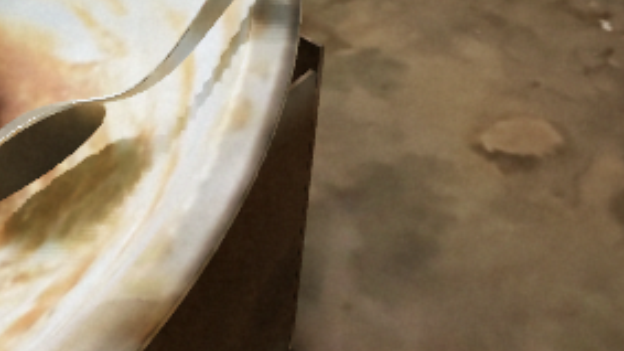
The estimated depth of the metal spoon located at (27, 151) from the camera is 287 mm.
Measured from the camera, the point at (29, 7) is 340 mm away.
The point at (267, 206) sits 381 mm from the camera.
